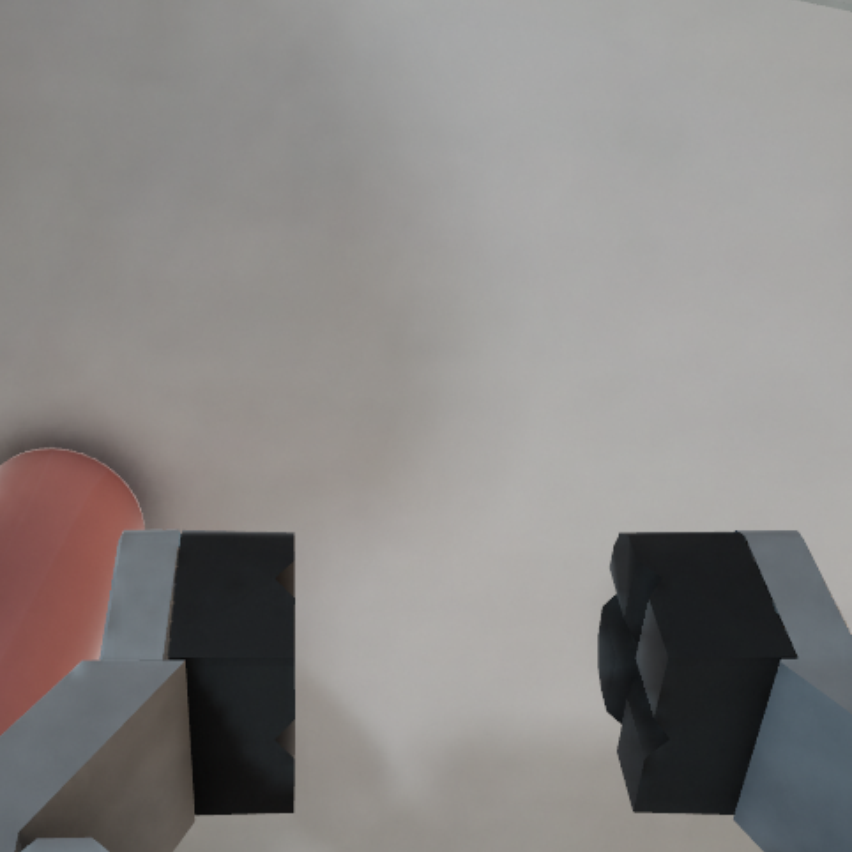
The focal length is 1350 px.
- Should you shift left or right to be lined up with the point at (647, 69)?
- Right.
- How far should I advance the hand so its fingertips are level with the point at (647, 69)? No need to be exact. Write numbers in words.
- Nine centimetres.
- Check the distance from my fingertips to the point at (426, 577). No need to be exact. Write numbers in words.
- Eleven centimetres.
